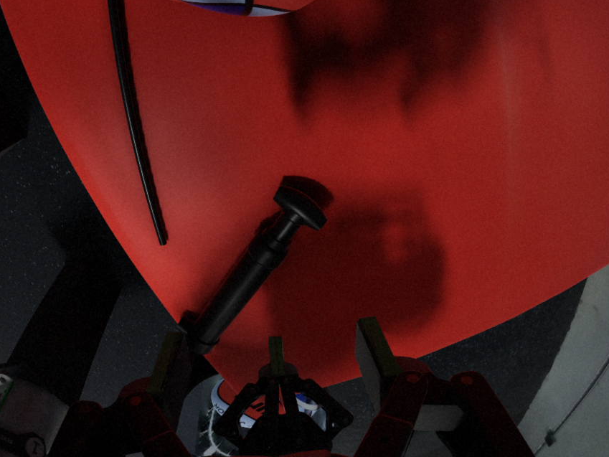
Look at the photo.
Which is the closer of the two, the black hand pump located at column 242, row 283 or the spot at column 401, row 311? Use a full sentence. Depth-wise, of the black hand pump located at column 242, row 283 and the spot at column 401, row 311, the nearer is the black hand pump located at column 242, row 283.
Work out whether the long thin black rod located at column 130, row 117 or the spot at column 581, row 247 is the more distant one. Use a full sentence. Between the spot at column 581, row 247 and the long thin black rod located at column 130, row 117, the one that lies farther from the camera is the spot at column 581, row 247.
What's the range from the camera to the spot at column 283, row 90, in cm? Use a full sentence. The camera is separated from the spot at column 283, row 90 by 24.9 centimeters.
